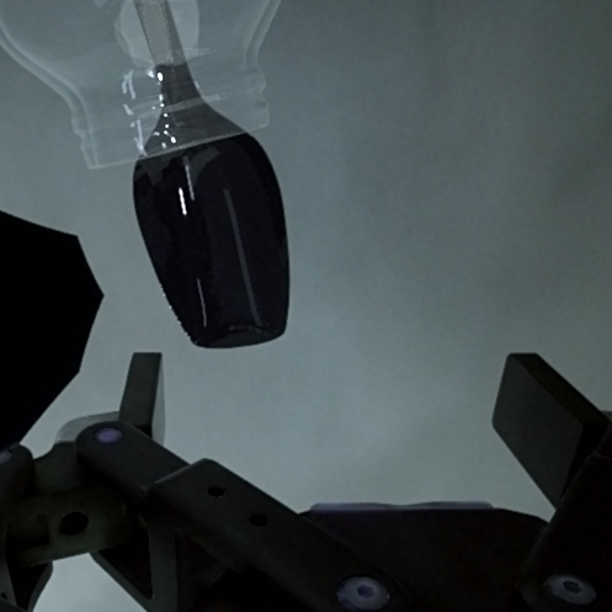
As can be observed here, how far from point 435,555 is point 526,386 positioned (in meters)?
0.074

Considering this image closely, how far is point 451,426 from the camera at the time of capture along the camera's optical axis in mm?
982

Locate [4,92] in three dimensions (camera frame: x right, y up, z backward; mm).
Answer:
(-292, 200, -632)

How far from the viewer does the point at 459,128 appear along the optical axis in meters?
0.895

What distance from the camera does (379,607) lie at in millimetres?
71

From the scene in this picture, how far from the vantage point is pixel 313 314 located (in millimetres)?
835

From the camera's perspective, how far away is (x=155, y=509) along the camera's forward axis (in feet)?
0.301

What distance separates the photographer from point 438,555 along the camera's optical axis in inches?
3.54

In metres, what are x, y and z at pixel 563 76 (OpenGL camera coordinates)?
(0.336, 0.293, -0.961)

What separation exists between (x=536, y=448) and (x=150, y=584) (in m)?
0.092

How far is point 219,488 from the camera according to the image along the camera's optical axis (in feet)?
0.299

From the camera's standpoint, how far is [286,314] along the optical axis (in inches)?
9.79

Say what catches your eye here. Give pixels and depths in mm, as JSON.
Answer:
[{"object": "black serving spoon", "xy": [223, 203], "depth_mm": 246}]

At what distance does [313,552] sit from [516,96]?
0.938m
